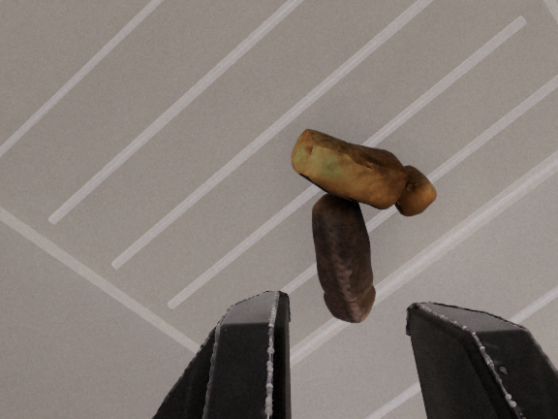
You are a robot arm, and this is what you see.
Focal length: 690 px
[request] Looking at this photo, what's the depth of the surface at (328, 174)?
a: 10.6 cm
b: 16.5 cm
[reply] a
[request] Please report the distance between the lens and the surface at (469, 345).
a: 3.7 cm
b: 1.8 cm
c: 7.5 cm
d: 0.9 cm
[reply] c
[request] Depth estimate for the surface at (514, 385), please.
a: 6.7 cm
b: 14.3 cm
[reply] a
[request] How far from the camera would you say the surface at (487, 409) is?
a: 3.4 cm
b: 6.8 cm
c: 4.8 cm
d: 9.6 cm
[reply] b
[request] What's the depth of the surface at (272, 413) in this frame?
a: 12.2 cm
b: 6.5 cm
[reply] b
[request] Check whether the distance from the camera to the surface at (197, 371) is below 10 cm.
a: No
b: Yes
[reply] b
